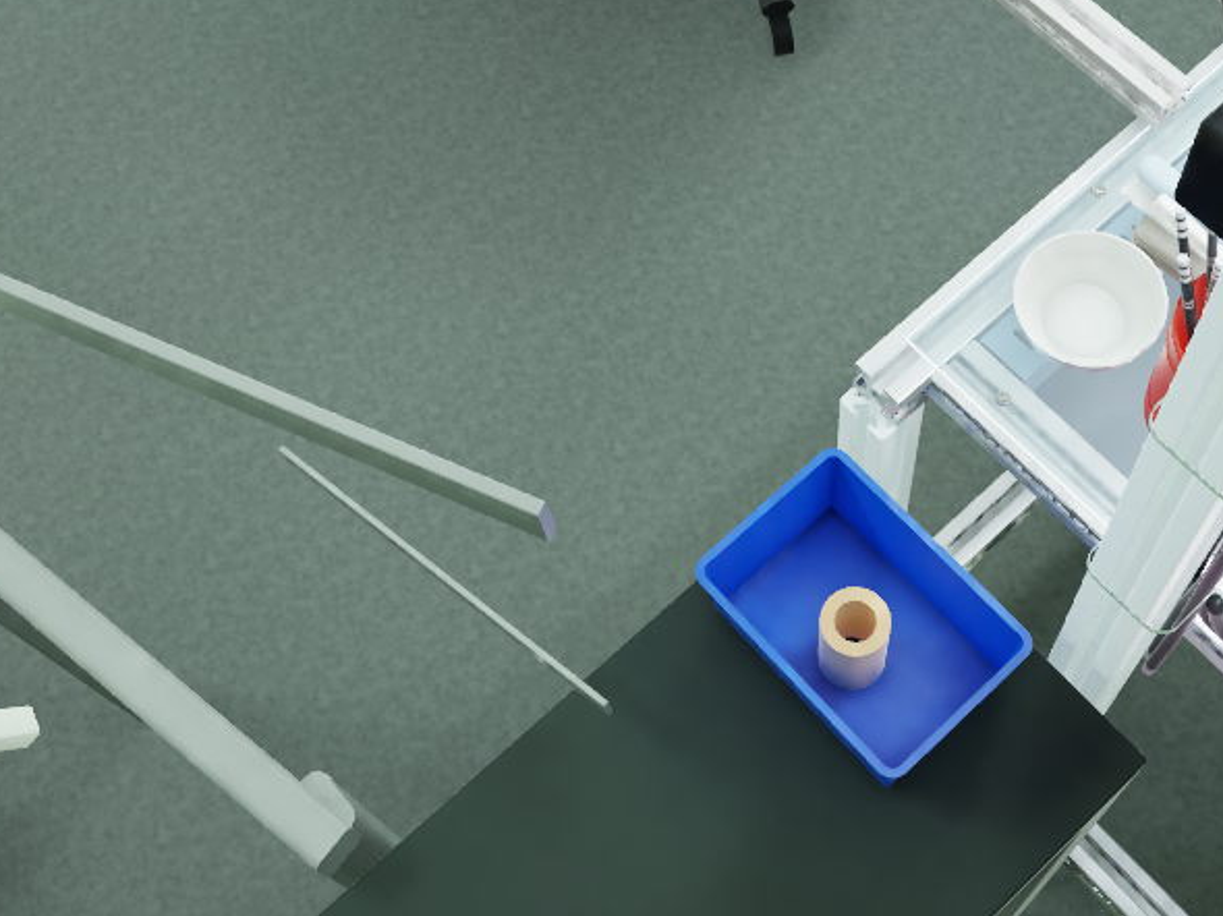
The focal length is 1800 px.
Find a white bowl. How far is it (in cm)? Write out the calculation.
Pixel: (1101, 307)
Edge pixels: (1036, 246), (1141, 352)
Span in the image = √((1141 − 1036)² + (352 − 246)²) = 149 px
Real span ≈ 9.1 cm
Distance from the camera = focal length × real span / span in the image = 1800 × 9.1 / 149 = 109.9 cm
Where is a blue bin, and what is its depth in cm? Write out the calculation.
Pixel: (786, 587)
Edge pixels: (760, 505), (963, 716)
Span in the image = √((963 − 760)² + (716 − 505)²) = 293 px
Real span ≈ 17.3 cm
Distance from the camera = focal length × real span / span in the image = 1800 × 17.3 / 293 = 106.3 cm
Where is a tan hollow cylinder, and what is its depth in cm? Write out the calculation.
Pixel: (836, 612)
Edge pixels: (819, 638), (889, 638)
Span in the image = 889 − 819 = 70 px
Real span ≈ 3.9 cm
Distance from the camera = focal length × real span / span in the image = 1800 × 3.9 / 70 = 100.3 cm
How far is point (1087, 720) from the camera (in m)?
1.06
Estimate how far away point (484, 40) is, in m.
2.18
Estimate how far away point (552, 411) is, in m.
1.96
